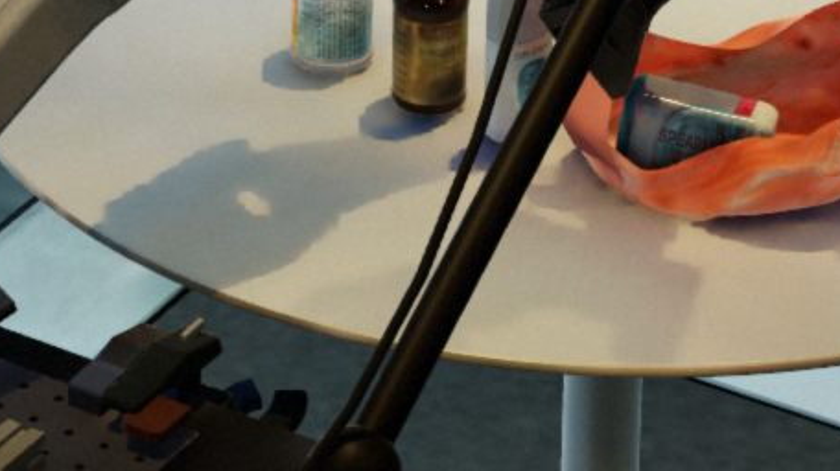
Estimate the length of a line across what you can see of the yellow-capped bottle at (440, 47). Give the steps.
Real size ≈ 4.9 cm
Edges: (392, 46), (467, 48)
Size in the image = √((467 - 392)² + (48 - 46)²) = 75 px
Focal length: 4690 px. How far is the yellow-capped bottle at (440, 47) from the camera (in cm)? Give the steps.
Depth = focal length · real size / size in the image = 4690 · 4.9 / 75 = 306.4 cm
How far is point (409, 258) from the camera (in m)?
2.895
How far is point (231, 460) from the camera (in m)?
2.781
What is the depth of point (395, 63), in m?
3.041
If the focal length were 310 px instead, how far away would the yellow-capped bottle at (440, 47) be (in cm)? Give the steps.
Depth = focal length · real size / size in the image = 310 · 4.9 / 75 = 20.3 cm
